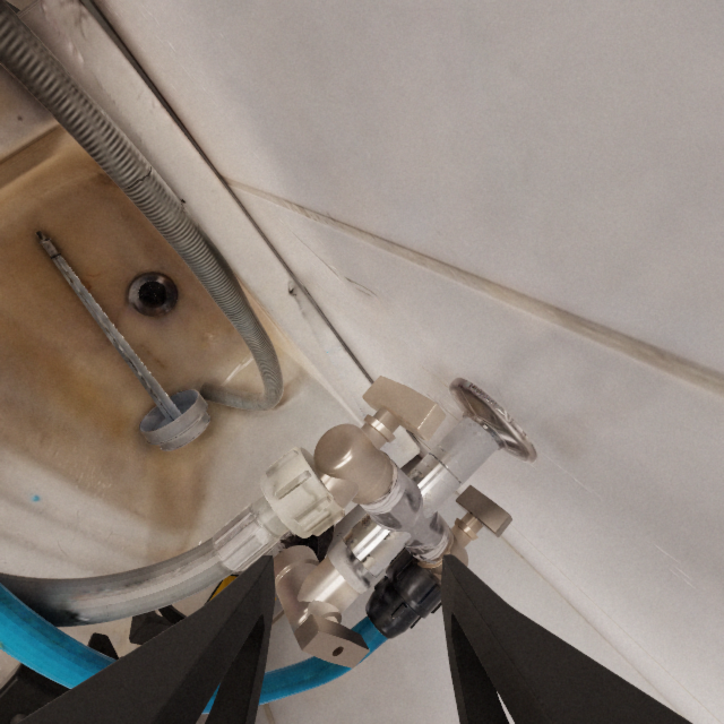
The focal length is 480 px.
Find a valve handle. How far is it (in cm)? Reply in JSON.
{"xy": [395, 399], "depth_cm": 19.7}
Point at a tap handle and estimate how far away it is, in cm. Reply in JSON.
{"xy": [336, 648], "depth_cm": 20.2}
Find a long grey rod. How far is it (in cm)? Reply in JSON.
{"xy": [183, 408], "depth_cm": 72.6}
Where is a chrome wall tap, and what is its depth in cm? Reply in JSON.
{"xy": [365, 482], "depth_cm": 19.0}
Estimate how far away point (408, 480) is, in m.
0.22
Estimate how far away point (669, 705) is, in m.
0.43
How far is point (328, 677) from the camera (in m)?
0.24
